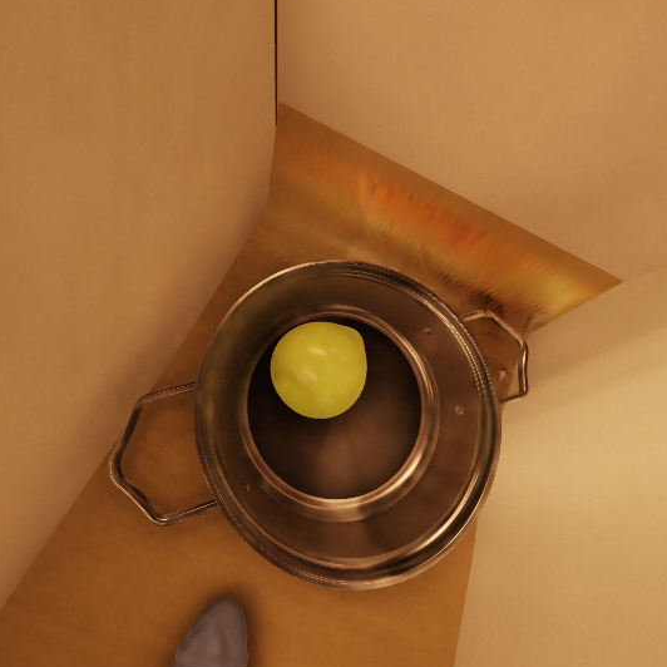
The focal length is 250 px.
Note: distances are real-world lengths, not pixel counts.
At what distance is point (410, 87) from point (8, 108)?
0.090m

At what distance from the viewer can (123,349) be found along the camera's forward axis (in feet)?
0.232

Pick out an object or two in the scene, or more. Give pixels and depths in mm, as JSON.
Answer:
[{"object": "silver pot", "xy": [311, 484], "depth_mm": 94}, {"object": "pear", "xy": [311, 372], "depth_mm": 74}]

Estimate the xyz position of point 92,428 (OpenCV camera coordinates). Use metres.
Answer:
(-0.076, 0.030, 0.072)

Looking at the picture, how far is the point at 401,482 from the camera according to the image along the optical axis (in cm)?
10.1

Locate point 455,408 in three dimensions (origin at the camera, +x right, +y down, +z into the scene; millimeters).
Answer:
(47, 31, 101)

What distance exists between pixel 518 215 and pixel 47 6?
4.85 inches

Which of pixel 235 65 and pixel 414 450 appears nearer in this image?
pixel 235 65

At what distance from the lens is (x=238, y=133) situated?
8.1cm

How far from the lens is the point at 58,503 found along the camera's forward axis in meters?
0.071

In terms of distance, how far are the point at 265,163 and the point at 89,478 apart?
138 mm

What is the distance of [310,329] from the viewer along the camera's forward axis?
82mm

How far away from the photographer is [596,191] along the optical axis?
0.085 metres

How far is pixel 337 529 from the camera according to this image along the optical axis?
83 mm

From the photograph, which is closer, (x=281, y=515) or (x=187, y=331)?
(x=281, y=515)

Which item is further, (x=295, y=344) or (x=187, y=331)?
(x=187, y=331)

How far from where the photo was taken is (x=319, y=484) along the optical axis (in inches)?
3.73

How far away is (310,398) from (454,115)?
3.73 inches
